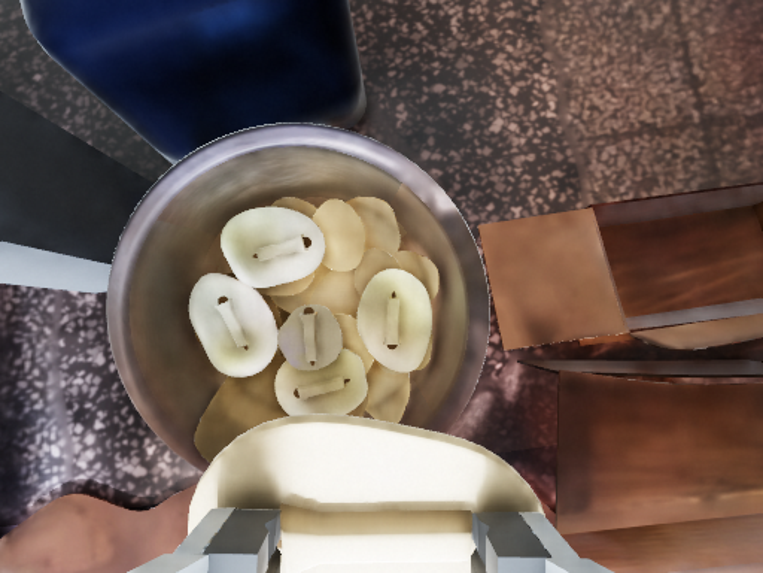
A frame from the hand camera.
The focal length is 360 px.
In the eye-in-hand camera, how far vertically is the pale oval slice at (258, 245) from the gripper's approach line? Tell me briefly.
10.7 cm up in the wrist view.

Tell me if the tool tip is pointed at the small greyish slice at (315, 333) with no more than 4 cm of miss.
no

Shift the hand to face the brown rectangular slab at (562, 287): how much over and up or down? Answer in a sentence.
Shift it 22.6 cm to the right and 8.2 cm up.

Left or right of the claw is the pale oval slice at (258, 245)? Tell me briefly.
Left for the pale oval slice at (258, 245).

